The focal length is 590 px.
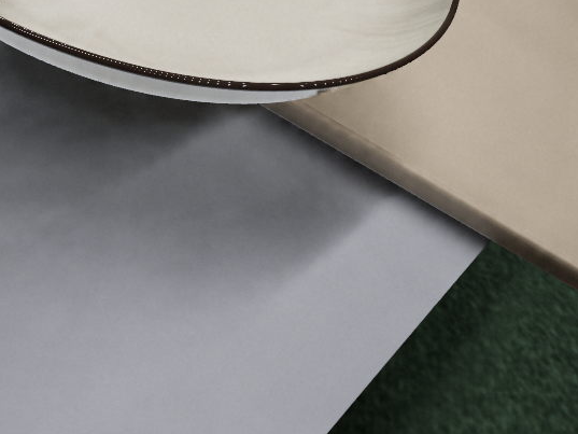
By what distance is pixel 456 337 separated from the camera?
1.024 metres

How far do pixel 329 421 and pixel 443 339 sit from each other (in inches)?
34.84

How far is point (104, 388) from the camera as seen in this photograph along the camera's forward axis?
0.146m

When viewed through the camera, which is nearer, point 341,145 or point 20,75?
point 20,75

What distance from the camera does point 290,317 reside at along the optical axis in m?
0.180

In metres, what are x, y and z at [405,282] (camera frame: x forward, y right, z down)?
(0.206, 0.037, 0.021)

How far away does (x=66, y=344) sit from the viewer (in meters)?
0.147

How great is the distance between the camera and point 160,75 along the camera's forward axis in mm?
119

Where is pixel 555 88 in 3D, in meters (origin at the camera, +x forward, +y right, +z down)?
(0.313, 0.129, -0.064)

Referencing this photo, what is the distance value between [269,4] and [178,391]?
12.0cm

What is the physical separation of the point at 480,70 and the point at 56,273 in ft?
0.743

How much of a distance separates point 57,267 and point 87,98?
67 millimetres

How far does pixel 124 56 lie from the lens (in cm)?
14.7

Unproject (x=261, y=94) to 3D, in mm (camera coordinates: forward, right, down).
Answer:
(133, -7, -28)

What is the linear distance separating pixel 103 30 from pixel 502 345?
1.015m

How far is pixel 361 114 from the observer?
0.799 ft

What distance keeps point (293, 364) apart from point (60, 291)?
0.224ft

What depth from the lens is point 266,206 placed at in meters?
0.200

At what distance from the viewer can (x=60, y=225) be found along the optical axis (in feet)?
0.539
